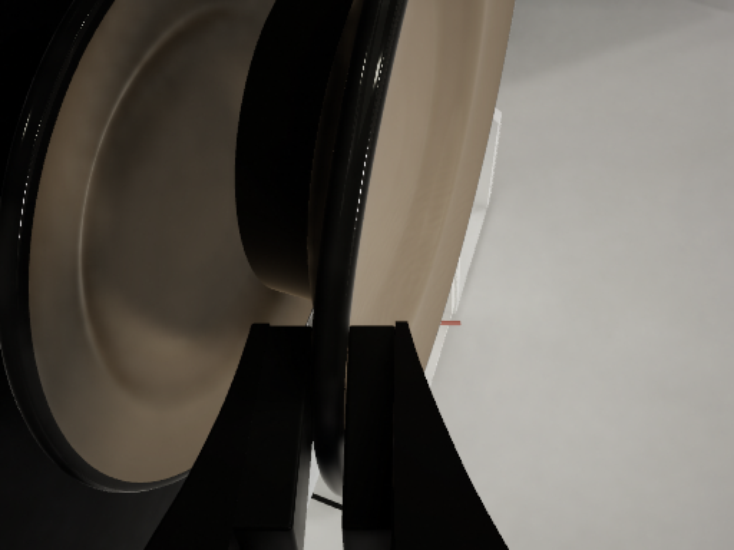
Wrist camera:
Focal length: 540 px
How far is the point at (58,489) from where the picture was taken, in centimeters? Approximately 23.9 cm.
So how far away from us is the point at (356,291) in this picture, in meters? Approximately 0.201 m.
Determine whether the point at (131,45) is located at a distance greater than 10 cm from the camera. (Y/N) Y.
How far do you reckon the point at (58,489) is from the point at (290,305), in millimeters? Approximately 143 mm.
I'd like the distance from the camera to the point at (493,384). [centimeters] Approximately 61.7 cm.
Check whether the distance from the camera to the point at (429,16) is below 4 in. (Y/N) N.
